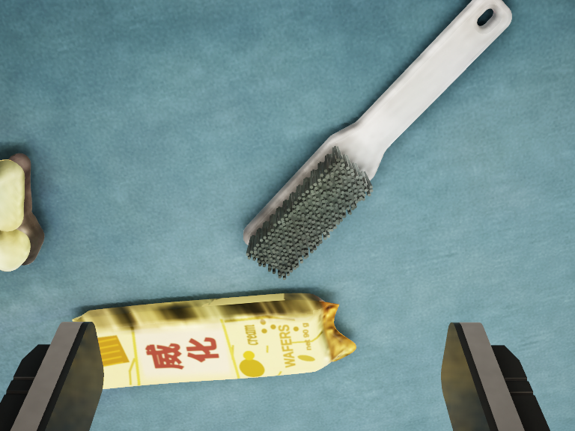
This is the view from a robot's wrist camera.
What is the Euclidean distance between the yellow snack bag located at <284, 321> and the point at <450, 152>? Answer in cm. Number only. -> 15.4
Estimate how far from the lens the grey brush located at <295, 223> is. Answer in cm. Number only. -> 38.2
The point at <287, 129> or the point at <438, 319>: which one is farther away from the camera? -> point at <438, 319>
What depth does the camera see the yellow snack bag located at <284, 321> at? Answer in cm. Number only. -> 42.8
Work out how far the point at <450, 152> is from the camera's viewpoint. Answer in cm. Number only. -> 39.6
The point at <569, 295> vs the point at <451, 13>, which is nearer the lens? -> point at <451, 13>
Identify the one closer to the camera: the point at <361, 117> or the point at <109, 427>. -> point at <361, 117>
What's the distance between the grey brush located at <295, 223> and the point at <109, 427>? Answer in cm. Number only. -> 25.4
